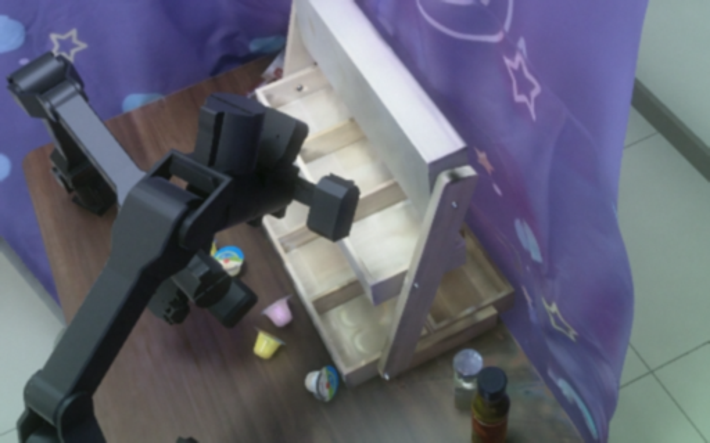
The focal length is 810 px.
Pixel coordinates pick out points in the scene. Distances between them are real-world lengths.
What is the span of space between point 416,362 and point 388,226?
0.691ft

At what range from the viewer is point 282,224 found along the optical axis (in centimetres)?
134.6

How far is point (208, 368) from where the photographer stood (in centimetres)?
120.7

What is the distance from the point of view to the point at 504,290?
3.898ft

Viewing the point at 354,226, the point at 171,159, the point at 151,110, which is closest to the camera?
the point at 171,159

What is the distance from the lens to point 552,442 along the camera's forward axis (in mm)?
1081

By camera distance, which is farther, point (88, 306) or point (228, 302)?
point (228, 302)

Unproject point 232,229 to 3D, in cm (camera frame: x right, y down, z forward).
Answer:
(-20.6, 1.3, 135.8)

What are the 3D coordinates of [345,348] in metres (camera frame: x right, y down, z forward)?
(-0.013, 0.188, 1.196)

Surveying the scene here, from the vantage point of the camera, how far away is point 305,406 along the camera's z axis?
45.39 inches

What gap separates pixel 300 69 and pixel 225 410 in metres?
0.518

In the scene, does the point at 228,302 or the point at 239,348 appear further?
the point at 239,348

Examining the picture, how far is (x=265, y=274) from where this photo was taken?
1295 millimetres

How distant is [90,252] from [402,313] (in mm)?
608

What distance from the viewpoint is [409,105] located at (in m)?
0.910

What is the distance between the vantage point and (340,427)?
112.8 centimetres

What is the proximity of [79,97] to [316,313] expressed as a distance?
1.459 ft
